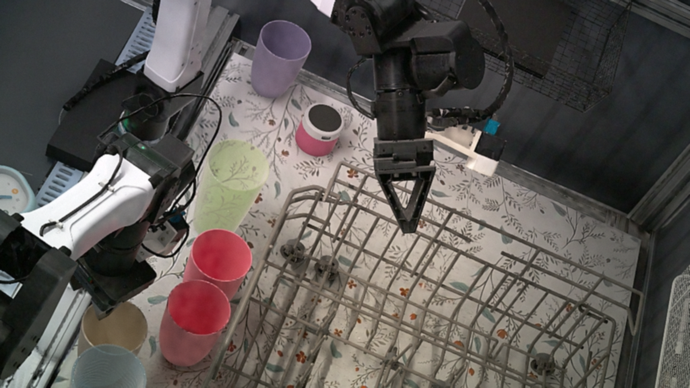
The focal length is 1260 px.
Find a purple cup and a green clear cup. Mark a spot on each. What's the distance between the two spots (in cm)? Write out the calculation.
Purple cup: pixel (270, 59), depth ≈ 183.2 cm
Green clear cup: pixel (227, 170), depth ≈ 170.8 cm
Gap in the image plane ≈ 17.1 cm
Depth gap = 183.2 - 170.8 = 12.4 cm
Distance = √(gap in the image plane² + depth gap²) = √(17.1² + 12.4²) = 21.1 cm
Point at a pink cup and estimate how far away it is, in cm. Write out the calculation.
Position in the image: (180, 334)
Opposite edges: (167, 360), (213, 284)
Apparent span = √((213 - 167)² + (360 - 284)²) = 89 px
True span ≈ 11.5 cm
Depth = focal length × true span / apparent span = 1260 × 11.5 / 89 = 162.8 cm
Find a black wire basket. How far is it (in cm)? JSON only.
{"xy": [601, 56], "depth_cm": 177.4}
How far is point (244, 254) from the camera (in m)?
1.626
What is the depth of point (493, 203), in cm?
193.1
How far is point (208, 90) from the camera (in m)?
1.906
